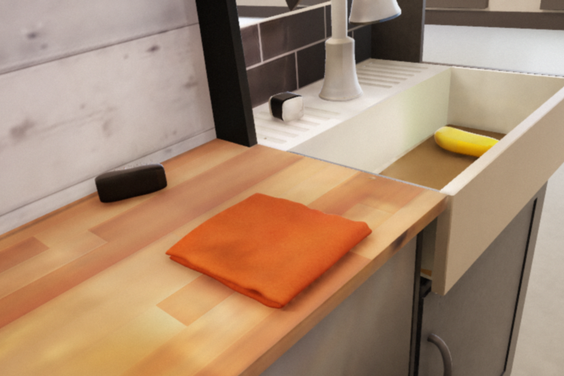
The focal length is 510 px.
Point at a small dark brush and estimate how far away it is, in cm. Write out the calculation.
Position in the image: (135, 184)
Opposite edges: (97, 190), (165, 173)
Apparent span = √((165 − 97)² + (190 − 173)²) = 70 px
Real span ≈ 5.9 cm
Depth = focal length × real span ÷ apparent span = 510 × 5.9 ÷ 70 = 43.0 cm
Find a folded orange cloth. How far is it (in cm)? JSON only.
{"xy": [224, 247], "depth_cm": 34.8}
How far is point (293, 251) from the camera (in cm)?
33.3
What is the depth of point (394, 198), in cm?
40.2
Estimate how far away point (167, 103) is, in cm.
50.3
